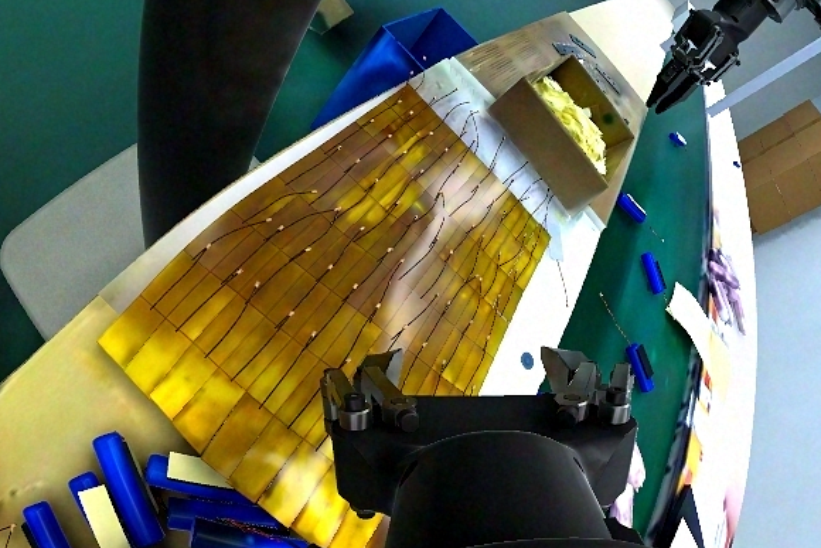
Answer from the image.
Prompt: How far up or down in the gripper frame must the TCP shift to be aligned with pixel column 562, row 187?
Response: 115 millimetres up

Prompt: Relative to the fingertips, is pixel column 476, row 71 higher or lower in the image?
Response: higher

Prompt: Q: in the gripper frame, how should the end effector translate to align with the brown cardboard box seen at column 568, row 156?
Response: 119 millimetres to the right / 148 millimetres up

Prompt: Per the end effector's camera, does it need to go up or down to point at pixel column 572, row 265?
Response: up

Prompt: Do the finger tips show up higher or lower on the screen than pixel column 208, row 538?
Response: higher

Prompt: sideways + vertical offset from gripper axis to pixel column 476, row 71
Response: 20 millimetres to the right / 266 millimetres up

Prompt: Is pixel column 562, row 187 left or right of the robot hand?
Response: right

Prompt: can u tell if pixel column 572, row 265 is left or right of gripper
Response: right

